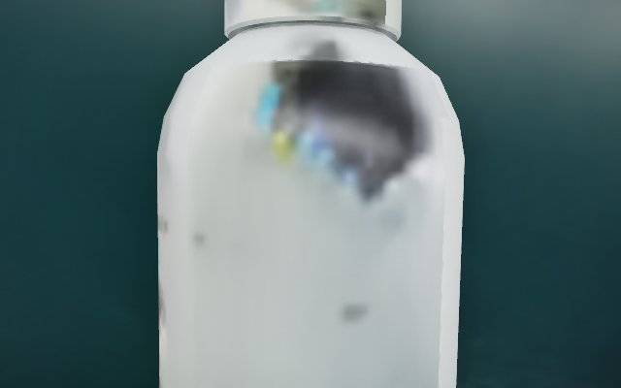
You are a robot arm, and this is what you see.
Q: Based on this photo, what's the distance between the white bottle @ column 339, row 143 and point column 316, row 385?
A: Approximately 29 mm.
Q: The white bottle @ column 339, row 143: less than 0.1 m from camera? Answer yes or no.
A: Yes.
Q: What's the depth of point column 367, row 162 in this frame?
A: About 64 mm.
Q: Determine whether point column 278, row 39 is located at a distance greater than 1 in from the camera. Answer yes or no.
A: Yes.
